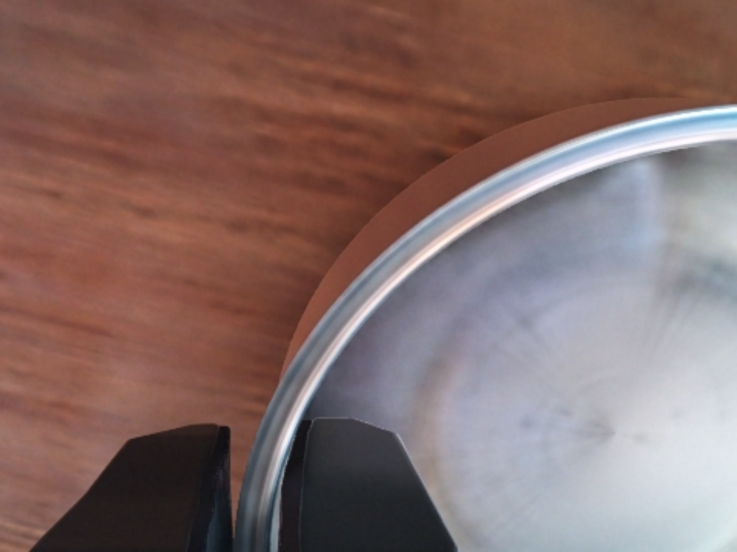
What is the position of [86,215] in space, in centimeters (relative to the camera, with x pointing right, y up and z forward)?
(-4.1, 0.9, 16.4)

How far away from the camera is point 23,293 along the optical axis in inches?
6.63

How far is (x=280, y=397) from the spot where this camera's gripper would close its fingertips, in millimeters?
27

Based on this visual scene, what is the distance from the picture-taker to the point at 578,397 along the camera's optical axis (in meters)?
0.145

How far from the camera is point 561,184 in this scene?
0.442 feet

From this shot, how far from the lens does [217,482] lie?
0.119 metres

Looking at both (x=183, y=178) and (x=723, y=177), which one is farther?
(x=183, y=178)

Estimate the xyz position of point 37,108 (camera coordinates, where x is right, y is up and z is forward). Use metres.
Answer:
(-0.046, 0.024, 0.157)

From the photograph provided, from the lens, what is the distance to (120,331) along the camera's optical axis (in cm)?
17.1

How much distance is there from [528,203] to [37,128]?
7.1cm

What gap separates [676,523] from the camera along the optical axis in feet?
0.506

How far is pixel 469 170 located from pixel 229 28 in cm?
4.9

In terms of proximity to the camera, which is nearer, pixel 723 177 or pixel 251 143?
pixel 723 177

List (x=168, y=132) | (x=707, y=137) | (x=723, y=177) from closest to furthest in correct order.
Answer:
(x=707, y=137), (x=723, y=177), (x=168, y=132)

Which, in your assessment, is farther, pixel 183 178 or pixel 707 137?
pixel 183 178

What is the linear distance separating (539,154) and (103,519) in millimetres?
54

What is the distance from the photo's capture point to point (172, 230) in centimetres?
16.5

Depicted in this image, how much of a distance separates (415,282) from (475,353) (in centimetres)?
1.2

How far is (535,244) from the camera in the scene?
137mm

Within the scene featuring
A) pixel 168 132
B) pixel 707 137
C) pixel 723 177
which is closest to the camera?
pixel 707 137

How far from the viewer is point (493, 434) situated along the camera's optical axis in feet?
0.481

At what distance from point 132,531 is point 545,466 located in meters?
0.062

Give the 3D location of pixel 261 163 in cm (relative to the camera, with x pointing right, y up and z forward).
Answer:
(-1.5, 1.6, 16.1)

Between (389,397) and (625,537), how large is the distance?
0.039 m

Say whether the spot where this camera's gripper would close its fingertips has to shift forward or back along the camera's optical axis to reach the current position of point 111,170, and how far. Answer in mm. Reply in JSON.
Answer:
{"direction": "forward", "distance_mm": 27}

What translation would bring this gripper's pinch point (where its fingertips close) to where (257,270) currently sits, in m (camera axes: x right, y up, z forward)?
(-0.004, 0.027, 0.034)

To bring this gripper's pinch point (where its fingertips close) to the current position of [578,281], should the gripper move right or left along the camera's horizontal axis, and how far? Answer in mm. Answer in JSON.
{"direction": "right", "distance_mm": 38}
